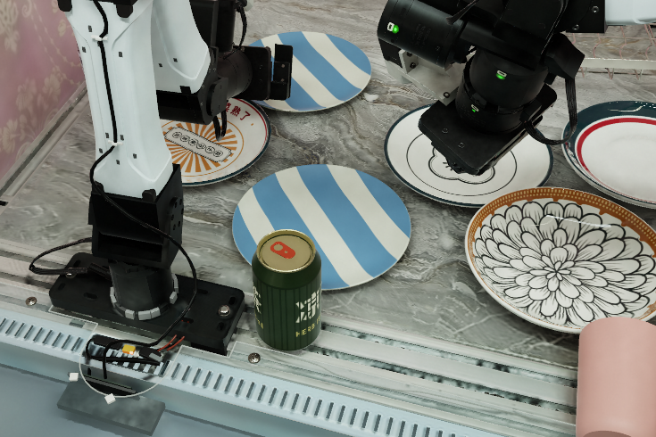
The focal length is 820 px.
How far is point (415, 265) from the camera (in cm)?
89.0
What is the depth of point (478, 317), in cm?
83.1
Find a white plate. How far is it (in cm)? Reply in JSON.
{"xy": [552, 273], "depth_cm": 85.7}
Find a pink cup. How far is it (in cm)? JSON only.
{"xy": [626, 370], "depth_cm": 68.7}
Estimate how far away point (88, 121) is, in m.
1.127
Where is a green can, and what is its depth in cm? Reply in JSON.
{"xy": [295, 264], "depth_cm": 74.9}
